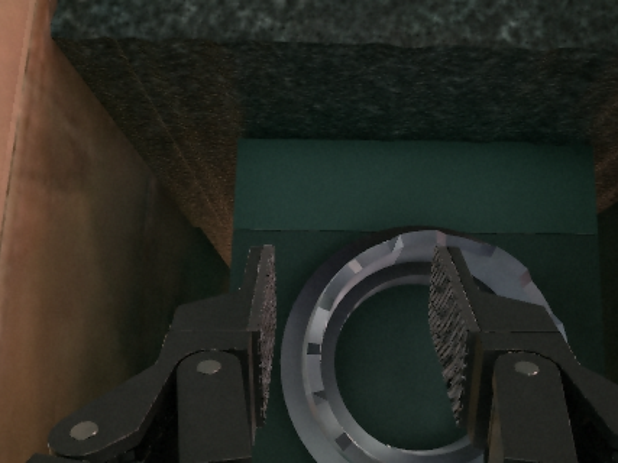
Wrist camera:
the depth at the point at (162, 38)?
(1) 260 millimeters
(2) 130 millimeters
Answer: 1
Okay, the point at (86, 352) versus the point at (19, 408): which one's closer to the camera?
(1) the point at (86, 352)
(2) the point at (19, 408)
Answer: 2
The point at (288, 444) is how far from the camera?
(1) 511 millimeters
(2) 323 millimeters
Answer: 2
